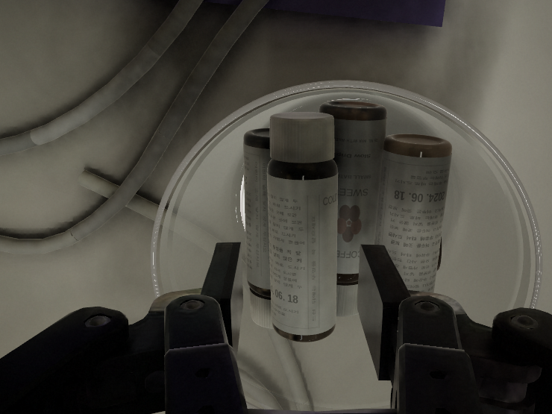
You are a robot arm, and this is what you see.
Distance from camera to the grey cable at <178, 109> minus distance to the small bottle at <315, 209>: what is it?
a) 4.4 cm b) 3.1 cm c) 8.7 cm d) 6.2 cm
a
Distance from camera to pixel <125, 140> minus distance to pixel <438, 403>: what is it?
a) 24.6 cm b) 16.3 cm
b
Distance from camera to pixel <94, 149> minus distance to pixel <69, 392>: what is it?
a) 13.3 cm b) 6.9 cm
a
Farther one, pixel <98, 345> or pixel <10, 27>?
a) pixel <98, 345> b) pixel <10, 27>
b
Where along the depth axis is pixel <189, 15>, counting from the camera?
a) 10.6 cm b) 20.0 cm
b
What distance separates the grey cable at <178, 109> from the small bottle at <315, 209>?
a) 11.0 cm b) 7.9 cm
b
